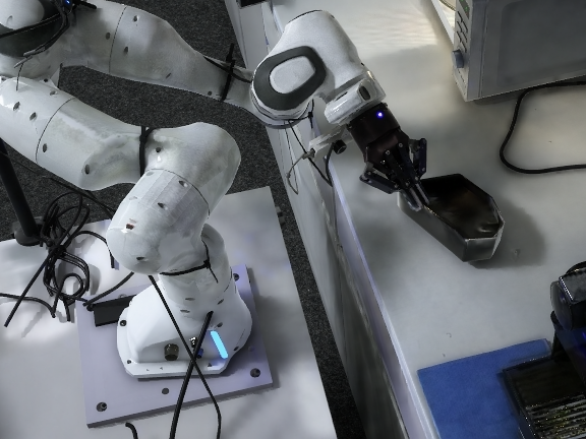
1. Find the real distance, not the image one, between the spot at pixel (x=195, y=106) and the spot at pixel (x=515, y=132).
approximately 1.56m
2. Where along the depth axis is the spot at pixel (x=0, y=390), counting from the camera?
approximately 1.72m
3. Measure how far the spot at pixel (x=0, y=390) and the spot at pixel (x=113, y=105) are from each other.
approximately 1.62m
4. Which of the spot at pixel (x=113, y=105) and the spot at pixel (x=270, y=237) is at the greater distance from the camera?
the spot at pixel (x=113, y=105)
